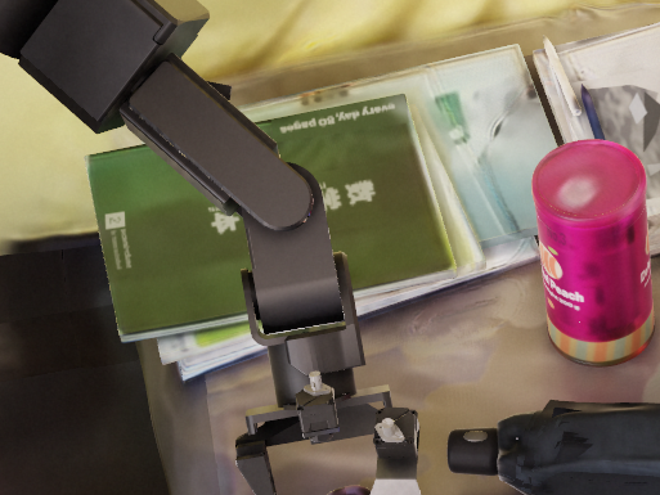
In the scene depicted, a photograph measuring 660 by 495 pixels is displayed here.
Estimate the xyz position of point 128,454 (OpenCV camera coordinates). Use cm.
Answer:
(-18.8, 19.3, 295.7)

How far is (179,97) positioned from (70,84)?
79 millimetres

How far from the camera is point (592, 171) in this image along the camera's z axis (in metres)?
2.262

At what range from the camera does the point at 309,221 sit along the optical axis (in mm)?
2206

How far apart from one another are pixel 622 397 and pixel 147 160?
43.6cm

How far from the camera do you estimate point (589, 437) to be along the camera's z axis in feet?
7.257

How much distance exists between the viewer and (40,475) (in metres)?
2.953

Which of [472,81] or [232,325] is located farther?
[472,81]

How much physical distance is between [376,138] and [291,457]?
0.296 metres

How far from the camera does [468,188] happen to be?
2.463 metres

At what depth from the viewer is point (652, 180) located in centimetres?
242.2

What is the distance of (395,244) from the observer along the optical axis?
2.401 m

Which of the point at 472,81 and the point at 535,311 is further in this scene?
the point at 472,81

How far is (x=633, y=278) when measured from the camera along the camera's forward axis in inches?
90.08

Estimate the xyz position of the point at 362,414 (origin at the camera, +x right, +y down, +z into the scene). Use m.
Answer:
(0.022, 0.116, 2.200)

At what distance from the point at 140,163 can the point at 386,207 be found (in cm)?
20.5

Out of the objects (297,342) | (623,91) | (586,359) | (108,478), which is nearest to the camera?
(297,342)

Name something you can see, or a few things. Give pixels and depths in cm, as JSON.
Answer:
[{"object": "white pen", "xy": [559, 70], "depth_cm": 250.7}, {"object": "magenta snack can", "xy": [610, 319], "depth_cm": 230.6}, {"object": "dark blue pencil", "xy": [587, 98], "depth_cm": 248.0}]
